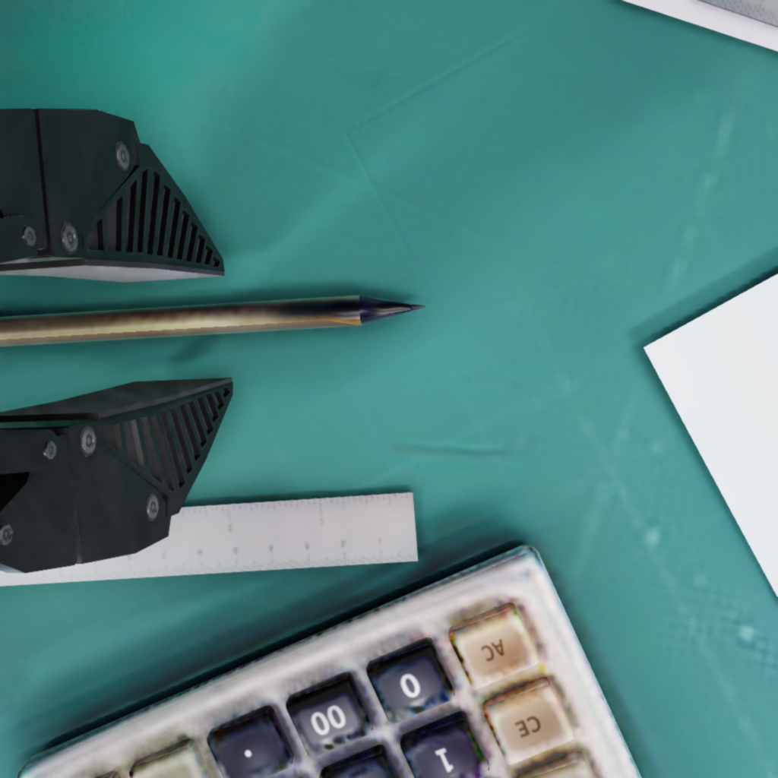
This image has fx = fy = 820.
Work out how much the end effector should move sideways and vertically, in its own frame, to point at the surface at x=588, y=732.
Move 106 mm right and 104 mm down.

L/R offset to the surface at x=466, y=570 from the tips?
From here, 74 mm right.

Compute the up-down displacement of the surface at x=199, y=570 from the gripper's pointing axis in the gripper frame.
You need 67 mm down.

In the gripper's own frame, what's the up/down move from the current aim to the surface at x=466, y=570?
Should be 65 mm down.

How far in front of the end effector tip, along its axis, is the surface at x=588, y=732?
The surface at x=588, y=732: 8 mm.

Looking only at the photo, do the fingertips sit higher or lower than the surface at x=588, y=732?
The fingertips are higher in the photo.

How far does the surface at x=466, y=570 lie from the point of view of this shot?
Maybe 221 mm.

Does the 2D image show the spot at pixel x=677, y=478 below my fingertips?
Yes.

